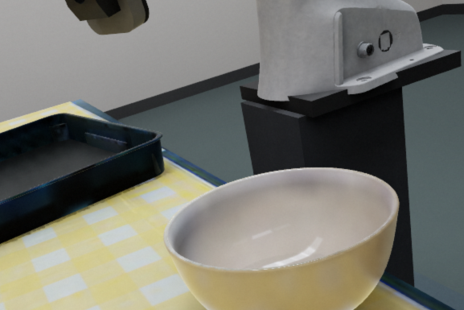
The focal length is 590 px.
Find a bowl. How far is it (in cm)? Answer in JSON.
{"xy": [231, 240], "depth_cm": 35.3}
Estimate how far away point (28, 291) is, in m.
0.41
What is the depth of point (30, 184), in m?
0.64
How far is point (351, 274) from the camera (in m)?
0.26
